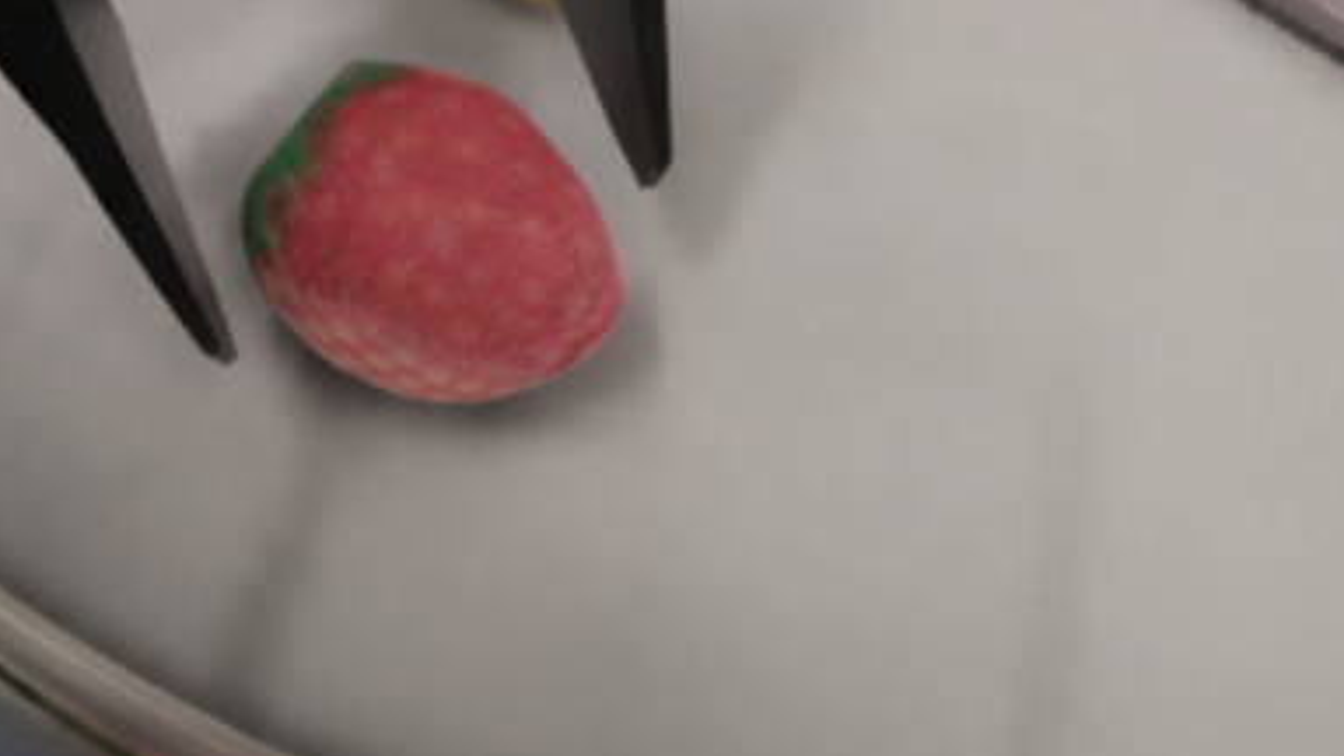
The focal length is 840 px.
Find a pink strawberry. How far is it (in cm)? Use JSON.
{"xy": [474, 201], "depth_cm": 11.2}
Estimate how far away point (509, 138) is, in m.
0.118
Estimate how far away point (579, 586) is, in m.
0.128
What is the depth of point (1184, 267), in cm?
17.1
